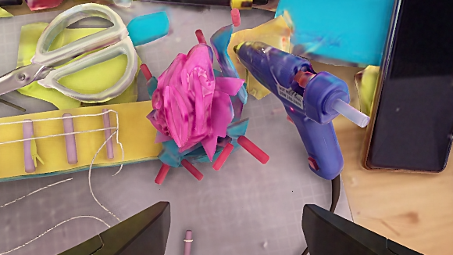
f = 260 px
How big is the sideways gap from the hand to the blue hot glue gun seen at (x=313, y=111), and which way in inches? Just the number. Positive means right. 2.0
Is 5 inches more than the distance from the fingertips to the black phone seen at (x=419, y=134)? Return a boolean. False
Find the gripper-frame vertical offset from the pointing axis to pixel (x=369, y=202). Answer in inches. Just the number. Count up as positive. -2.3
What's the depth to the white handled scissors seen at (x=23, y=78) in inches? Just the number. 9.1
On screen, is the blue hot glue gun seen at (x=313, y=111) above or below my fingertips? Above
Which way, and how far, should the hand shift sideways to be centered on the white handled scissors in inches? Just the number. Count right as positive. -7.0
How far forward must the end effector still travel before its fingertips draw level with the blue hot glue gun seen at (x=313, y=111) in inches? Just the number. 2.7
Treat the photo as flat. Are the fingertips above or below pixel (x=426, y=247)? Above
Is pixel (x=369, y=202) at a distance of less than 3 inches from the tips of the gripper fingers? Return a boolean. False
